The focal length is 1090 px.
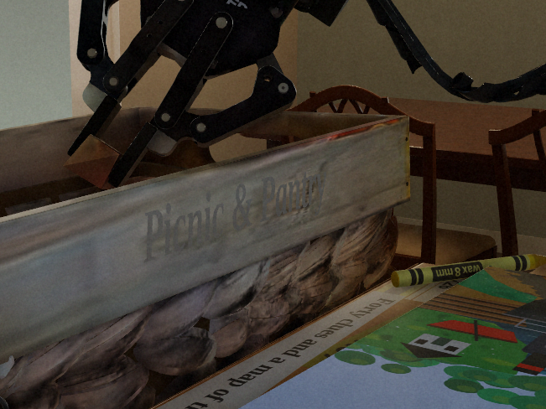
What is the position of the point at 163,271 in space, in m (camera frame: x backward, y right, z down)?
(-0.416, -0.042, 0.026)

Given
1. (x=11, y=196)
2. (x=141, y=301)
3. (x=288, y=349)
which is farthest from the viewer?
(x=11, y=196)

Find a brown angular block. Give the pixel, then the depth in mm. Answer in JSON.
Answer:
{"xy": [96, 152], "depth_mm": 546}

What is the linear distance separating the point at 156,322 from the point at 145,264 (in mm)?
28

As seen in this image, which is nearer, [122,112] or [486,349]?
[486,349]

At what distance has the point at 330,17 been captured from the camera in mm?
669

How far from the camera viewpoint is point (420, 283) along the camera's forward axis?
1.771 ft

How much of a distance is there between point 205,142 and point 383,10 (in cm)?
15.8

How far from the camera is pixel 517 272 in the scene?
1.742 feet

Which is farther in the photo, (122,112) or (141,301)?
(122,112)

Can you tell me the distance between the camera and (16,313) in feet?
1.164

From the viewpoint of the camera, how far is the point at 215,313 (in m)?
0.458

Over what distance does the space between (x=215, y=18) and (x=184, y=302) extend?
7.42 inches

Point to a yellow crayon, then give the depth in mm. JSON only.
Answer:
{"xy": [448, 271], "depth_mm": 544}

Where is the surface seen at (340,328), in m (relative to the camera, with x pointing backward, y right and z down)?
(-0.477, 0.029, 0.054)

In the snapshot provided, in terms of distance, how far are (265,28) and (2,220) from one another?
10.10 inches

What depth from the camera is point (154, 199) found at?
16.06 inches

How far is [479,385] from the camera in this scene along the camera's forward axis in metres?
0.392

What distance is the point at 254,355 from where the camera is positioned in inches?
17.50
